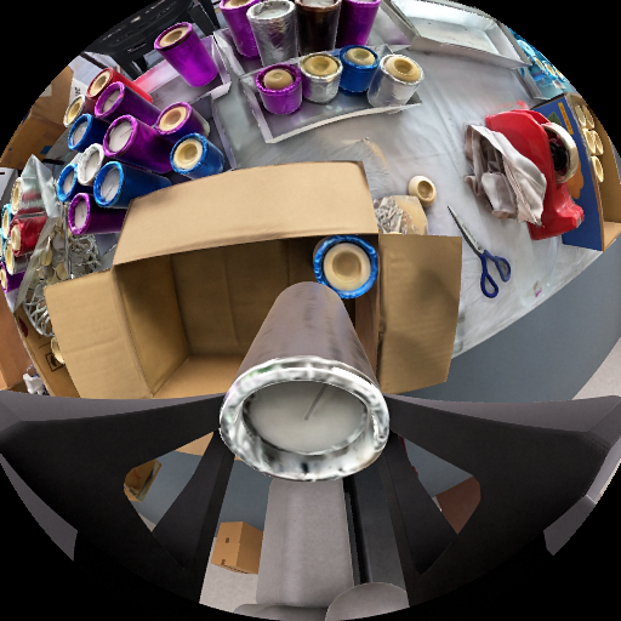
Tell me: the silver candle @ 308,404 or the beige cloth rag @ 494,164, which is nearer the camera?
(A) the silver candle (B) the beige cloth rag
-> (A) the silver candle
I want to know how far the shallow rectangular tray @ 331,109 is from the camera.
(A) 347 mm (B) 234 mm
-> (B) 234 mm
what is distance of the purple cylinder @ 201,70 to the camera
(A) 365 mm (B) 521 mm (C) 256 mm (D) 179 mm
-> (D) 179 mm
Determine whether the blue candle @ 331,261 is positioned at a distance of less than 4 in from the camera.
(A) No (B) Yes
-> (A) No
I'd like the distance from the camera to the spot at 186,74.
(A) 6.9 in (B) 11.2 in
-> (A) 6.9 in
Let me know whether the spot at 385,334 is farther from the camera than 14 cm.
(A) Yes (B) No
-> (A) Yes
